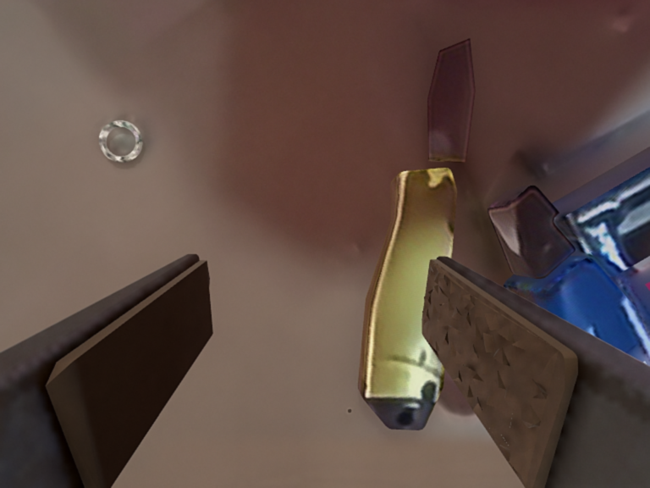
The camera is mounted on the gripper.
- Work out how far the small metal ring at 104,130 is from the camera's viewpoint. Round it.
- 15 cm
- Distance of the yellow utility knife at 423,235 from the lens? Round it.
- 14 cm
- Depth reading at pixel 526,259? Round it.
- 14 cm
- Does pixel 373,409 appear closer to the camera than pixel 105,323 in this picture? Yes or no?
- no
